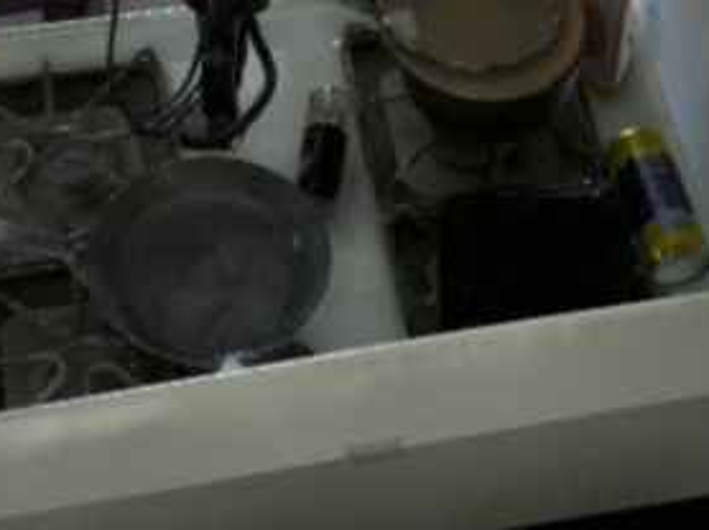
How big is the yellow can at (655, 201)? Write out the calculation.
Actual size ≈ 14.8 cm
Endpoints: (627, 129), (688, 283)
Apparent size = sqrt((688 - 627)^2 + (283 - 129)^2) = 166 px
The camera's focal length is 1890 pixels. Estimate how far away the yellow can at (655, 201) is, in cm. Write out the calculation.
Distance = focal length * actual size / apparent size = 1890 * 14.8 / 166 = 168.5 cm
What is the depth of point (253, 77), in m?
1.803
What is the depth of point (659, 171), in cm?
166.9
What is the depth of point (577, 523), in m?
1.444
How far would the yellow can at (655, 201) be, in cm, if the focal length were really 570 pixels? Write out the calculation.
Distance = focal length * actual size / apparent size = 570 * 14.8 / 166 = 50.8 cm
